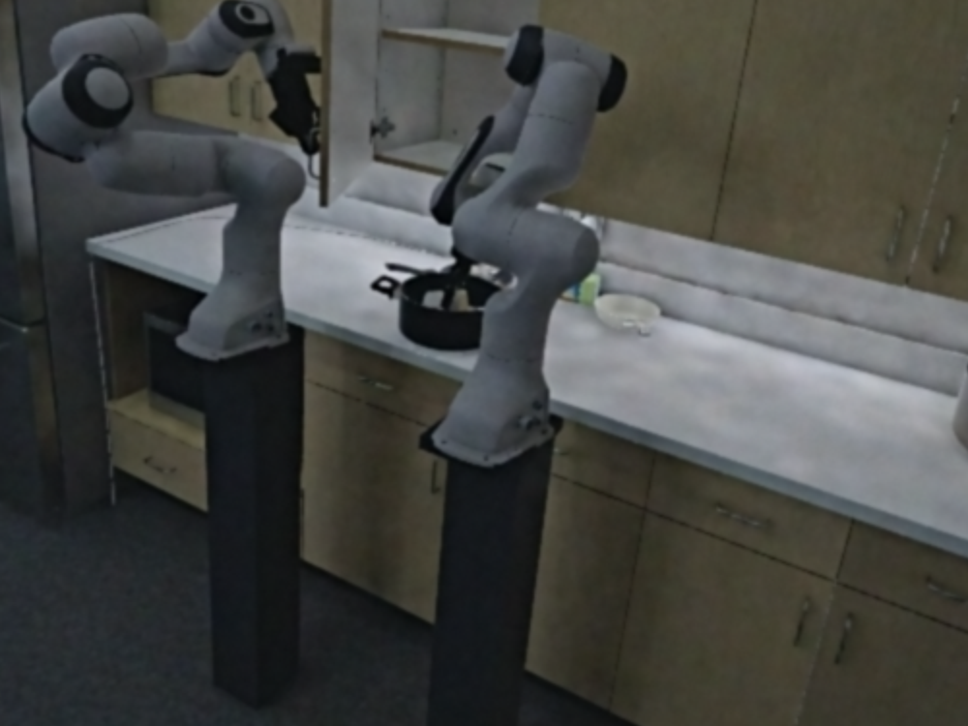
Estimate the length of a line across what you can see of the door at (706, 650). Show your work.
True size ≈ 37.5 cm
Edge pixels: (625, 627), (806, 678)
Apparent size = √((806 - 625)² + (678 - 627)²) = 188 px
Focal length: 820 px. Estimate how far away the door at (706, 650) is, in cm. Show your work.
Distance = focal length × true size / apparent size = 820 × 37.5 / 188 = 163.6 cm
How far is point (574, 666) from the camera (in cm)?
188.8
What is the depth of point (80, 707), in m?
1.883
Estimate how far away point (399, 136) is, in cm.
215.7
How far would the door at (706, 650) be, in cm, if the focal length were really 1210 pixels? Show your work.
Distance = focal length × true size / apparent size = 1210 × 37.5 / 188 = 241.4 cm
